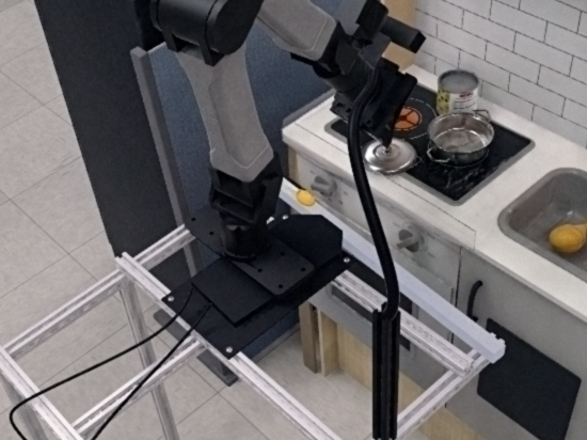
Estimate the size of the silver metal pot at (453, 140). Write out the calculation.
True size ~ 9.6 cm
Edge pixels: (430, 140), (493, 134)
Size in pixels = sqrt((493 - 430)**2 + (140 - 134)**2) = 63 px
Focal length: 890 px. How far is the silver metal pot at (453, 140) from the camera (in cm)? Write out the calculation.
Distance = focal length * true size / size in pixels = 890 * 9.6 / 63 = 135.6 cm
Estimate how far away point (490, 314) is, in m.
1.32
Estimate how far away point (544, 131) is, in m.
1.40
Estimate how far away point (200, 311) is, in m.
1.16
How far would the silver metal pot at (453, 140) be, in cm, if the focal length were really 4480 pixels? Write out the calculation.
Distance = focal length * true size / size in pixels = 4480 * 9.6 / 63 = 682.7 cm
